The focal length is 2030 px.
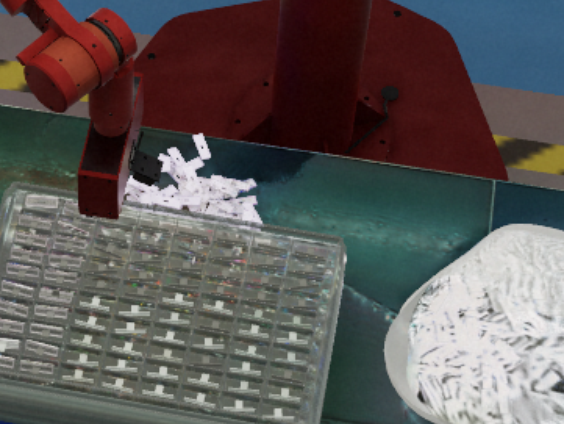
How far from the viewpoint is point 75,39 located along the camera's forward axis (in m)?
1.945

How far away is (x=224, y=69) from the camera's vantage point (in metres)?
3.225

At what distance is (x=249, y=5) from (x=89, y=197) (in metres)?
1.252

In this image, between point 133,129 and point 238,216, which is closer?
point 133,129

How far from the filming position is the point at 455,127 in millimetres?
3189

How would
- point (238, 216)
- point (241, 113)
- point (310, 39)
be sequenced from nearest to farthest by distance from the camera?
1. point (238, 216)
2. point (310, 39)
3. point (241, 113)

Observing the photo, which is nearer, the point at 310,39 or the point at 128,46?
the point at 128,46

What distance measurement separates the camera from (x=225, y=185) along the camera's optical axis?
94.29 inches

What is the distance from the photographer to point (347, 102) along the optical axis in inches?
118.68

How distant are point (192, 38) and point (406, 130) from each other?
1.245ft

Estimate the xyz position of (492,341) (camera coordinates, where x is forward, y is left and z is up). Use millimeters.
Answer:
(2284, -236, -145)

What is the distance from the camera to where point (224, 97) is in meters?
3.194

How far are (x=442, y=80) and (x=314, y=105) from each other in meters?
0.329

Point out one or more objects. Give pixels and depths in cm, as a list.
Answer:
- clear plastic tray (171, 407): 212.9 cm

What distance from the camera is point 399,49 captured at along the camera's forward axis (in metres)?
3.270

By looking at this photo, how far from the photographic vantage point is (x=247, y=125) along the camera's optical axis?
3.154 metres

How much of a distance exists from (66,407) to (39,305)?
113mm

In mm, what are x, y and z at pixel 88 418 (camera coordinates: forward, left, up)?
(2177, 208, -221)
